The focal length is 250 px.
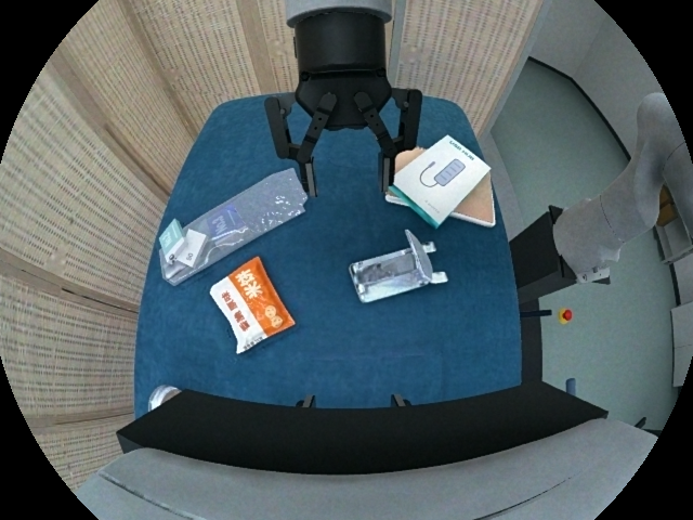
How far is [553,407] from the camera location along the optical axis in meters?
0.031

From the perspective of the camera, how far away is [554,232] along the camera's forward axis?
39.4 centimetres

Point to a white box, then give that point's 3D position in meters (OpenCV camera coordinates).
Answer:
[457,178], at (0.200, -0.147, 0.399)

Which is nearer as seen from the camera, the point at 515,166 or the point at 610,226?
the point at 610,226

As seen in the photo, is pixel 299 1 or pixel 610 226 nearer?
pixel 299 1

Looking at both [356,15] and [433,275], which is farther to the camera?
[433,275]

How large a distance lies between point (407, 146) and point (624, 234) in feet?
1.406

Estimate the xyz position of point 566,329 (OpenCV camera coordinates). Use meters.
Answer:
(1.310, 0.415, 1.018)

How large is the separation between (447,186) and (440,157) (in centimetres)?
7.0

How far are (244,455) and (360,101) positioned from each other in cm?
21.7

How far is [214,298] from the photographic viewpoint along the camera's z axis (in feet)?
1.156

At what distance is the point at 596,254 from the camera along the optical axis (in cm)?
30.1

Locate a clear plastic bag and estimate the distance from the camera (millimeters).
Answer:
(286, 197), 410 millimeters

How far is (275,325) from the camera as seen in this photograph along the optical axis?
33.4cm

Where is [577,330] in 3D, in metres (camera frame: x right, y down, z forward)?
(1.427, 0.438, 1.009)

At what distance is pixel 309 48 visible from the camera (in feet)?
0.440

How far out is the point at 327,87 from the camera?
170 millimetres

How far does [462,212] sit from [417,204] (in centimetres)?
9.3

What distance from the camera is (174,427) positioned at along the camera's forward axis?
0.097 ft
